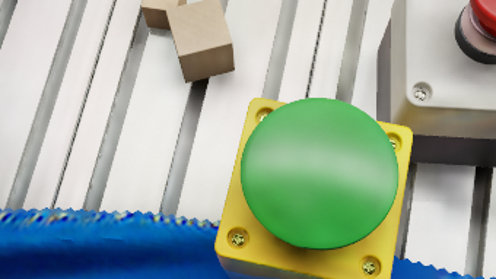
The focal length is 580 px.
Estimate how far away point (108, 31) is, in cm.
33.0
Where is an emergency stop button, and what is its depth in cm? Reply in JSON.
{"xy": [492, 57], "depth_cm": 24.1}
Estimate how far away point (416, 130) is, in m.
0.266
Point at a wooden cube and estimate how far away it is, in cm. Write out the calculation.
Position in the image: (203, 37)
Edges: (193, 3), (211, 75)
Size in the image = √((211 − 193)² + (75 − 3)²) = 74 px
Physical size ≈ 3.9 cm
Depth = focal length × physical size / size in the image = 580 × 3.9 / 74 = 30.6 cm
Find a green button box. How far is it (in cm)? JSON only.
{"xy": [289, 187], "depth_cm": 21.0}
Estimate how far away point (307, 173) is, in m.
0.210
